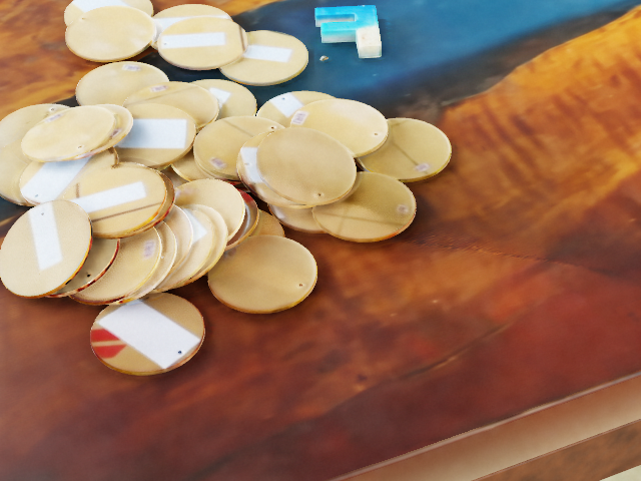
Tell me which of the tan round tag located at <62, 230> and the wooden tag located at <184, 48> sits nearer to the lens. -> The tan round tag
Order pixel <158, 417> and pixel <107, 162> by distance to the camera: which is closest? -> Pixel <158, 417>
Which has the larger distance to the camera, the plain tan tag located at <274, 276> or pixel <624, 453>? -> Pixel <624, 453>
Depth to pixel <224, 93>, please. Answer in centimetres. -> About 79.7 cm
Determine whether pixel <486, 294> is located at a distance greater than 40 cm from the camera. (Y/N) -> Y
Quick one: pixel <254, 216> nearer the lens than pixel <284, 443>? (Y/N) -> N
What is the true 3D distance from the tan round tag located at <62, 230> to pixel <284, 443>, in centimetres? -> About 15.5 cm
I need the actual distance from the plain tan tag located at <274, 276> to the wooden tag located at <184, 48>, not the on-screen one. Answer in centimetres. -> About 19.4 cm
